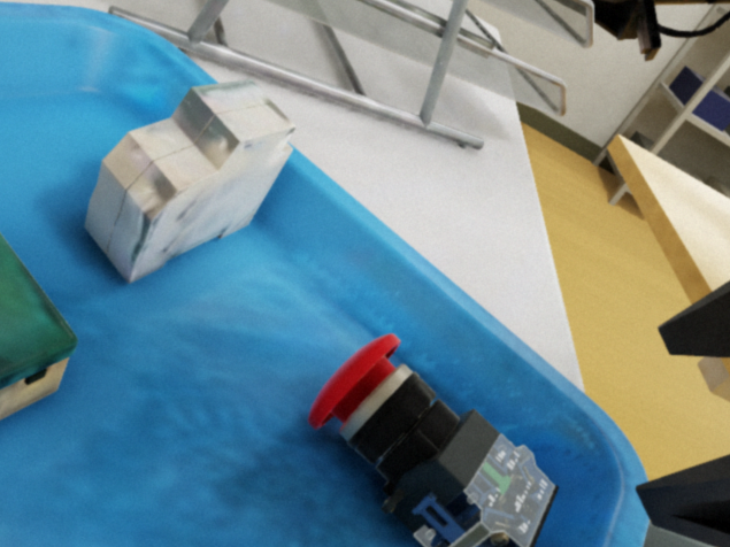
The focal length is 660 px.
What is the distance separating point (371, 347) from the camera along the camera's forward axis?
201 millimetres

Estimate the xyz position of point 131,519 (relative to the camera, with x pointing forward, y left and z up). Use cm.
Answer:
(17.2, 5.7, -6.1)

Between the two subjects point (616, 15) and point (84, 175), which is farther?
point (616, 15)

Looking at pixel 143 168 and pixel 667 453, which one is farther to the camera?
pixel 667 453

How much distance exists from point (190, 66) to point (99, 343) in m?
0.157

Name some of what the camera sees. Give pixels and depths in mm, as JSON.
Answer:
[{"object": "white circuit breaker", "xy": [229, 167], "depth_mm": 226}]

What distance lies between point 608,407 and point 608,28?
50.61 inches

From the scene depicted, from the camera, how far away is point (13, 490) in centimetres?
16.5

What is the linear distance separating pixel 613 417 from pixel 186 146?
1.635 meters

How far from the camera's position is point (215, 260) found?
259 mm

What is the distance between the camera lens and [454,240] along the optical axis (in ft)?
1.205

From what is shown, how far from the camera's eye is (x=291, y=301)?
0.261 m

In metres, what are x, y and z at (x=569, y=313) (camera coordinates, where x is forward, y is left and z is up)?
(1.958, -0.619, -0.119)

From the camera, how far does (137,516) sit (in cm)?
17.3

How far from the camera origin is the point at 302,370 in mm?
236

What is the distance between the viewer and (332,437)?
0.722ft

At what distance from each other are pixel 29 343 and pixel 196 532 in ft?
0.206

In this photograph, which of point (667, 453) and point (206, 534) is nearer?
point (206, 534)
